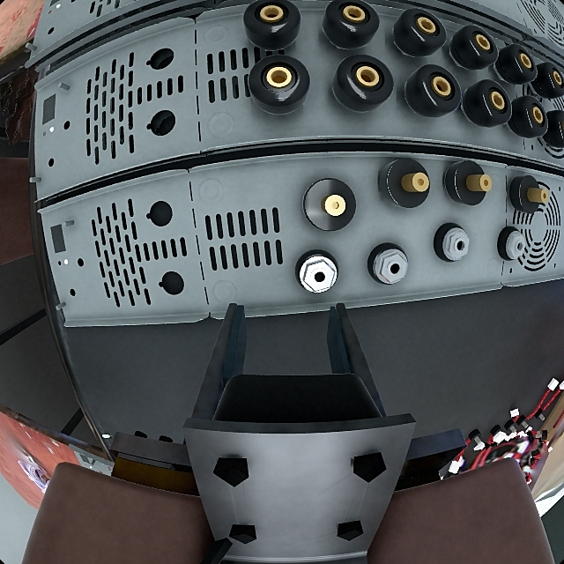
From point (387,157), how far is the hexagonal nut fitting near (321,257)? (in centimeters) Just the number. 8.2
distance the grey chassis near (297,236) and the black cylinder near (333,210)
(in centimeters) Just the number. 4.1
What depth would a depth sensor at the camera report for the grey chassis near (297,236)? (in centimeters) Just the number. 17.6
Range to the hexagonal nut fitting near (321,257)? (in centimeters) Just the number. 17.0
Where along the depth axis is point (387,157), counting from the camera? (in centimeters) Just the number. 16.0
